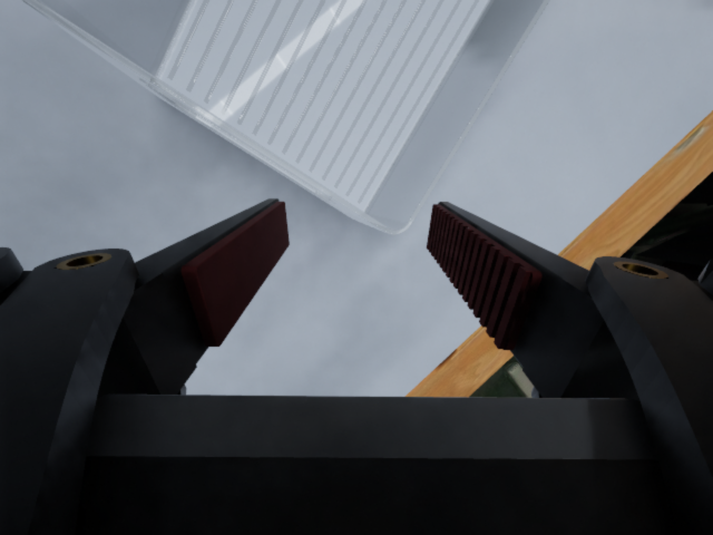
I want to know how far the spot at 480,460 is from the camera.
1.8 cm
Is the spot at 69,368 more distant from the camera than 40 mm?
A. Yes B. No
B
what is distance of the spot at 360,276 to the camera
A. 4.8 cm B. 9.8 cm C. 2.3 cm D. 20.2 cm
D
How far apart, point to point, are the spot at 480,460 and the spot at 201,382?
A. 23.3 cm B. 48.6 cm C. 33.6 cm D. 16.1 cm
A
